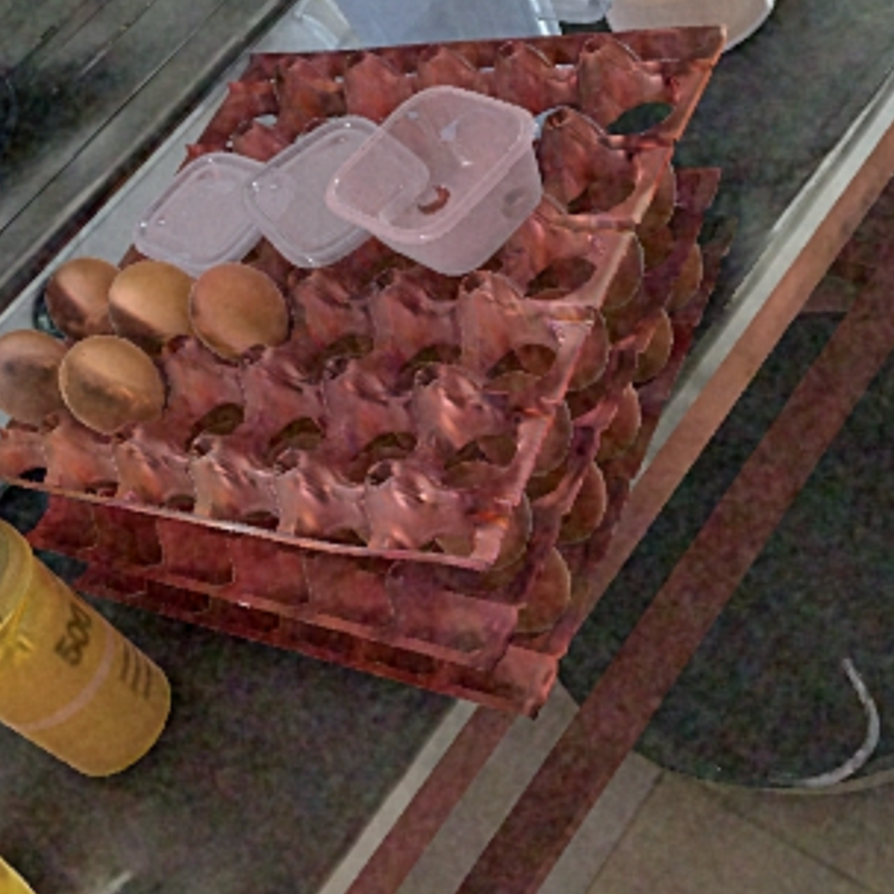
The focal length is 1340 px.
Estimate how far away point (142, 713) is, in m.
0.657
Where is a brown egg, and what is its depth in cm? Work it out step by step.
Pixel: (116, 366)
Opposite edges: (64, 398), (155, 368)
Size in pixels = sqrt((155 - 64)^2 + (398 - 368)^2) = 96 px
Real size ≈ 4.1 cm
Distance = focal length * real size / size in pixels = 1340 * 4.1 / 96 = 57.2 cm
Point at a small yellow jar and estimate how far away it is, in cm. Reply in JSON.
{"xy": [69, 680], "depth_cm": 61.6}
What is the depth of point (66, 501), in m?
0.689
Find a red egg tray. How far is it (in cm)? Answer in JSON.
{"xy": [395, 521], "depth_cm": 51.3}
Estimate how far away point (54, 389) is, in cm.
62.5
